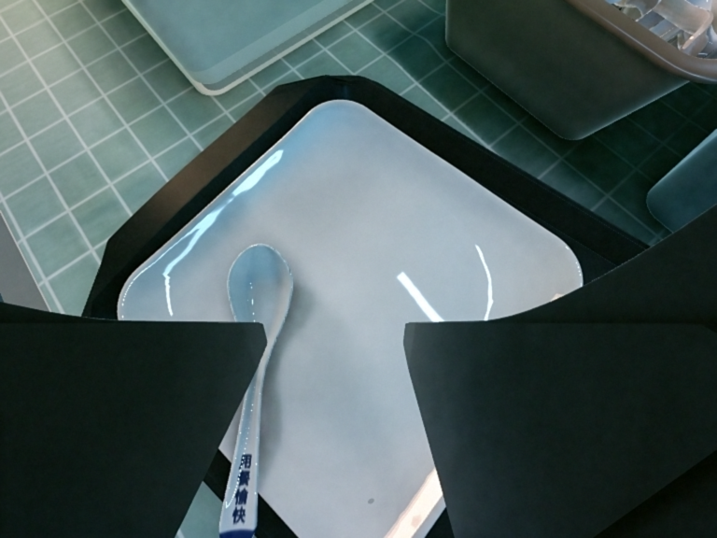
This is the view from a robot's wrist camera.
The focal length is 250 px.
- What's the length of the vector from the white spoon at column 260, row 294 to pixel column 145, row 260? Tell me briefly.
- About 81 millimetres.
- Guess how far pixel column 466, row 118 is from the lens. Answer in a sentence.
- That's 231 millimetres.
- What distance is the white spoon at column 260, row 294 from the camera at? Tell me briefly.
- Roughly 175 millimetres.
